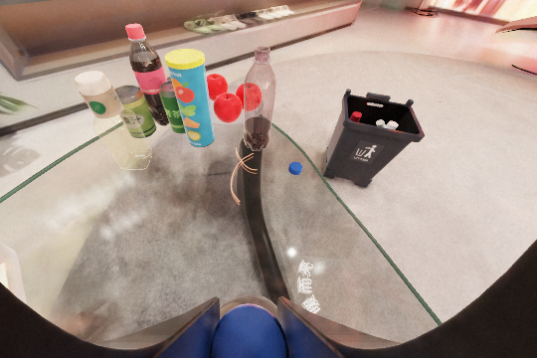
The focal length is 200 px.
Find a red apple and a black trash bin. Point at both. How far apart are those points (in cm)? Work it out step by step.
Red apple: pixel (229, 105), depth ≈ 50.0 cm
Black trash bin: pixel (355, 155), depth ≈ 78.4 cm
Offset across the image ≈ 47.6 cm
Depth offset = 78.4 − 50.0 = 28.4 cm
Straight-line distance = √(offset across the image² + depth offset²) = √(47.6² + 28.4²) = 55.4 cm
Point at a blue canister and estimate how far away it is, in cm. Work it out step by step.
Pixel: (189, 105)
Edge pixels: (179, 108), (209, 103)
Size in pixels = √((209 − 179)² + (108 − 103)²) = 30 px
Physical size ≈ 6.4 cm
Distance from the camera = focal length × physical size ÷ size in pixels = 200 × 6.4 ÷ 30 = 42.7 cm
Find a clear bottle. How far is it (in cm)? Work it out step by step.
Pixel: (258, 105)
Edge pixels: (260, 45), (260, 150)
Size in pixels = 150 − 45 = 105 px
Physical size ≈ 20.9 cm
Distance from the camera = focal length × physical size ÷ size in pixels = 200 × 20.9 ÷ 105 = 39.8 cm
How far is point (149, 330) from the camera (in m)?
0.05
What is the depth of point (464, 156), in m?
1.04
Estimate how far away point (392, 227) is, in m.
0.77
